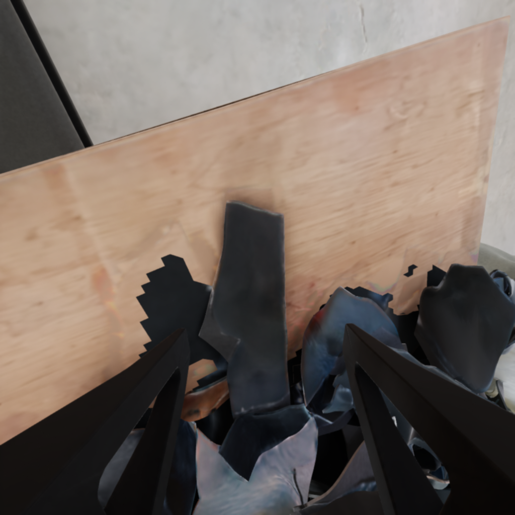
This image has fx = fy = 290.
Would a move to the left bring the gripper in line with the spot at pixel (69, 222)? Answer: Yep
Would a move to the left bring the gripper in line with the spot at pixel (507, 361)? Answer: Nope
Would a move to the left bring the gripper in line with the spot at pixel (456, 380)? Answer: Nope
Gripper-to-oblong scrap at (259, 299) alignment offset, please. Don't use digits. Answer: Left two millimetres, up three millimetres
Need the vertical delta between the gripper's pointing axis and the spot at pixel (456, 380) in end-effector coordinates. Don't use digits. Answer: Down fifty-one millimetres
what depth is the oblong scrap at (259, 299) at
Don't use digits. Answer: One hundred thirty-four millimetres
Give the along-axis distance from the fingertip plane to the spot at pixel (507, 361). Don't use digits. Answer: Ninety-eight millimetres
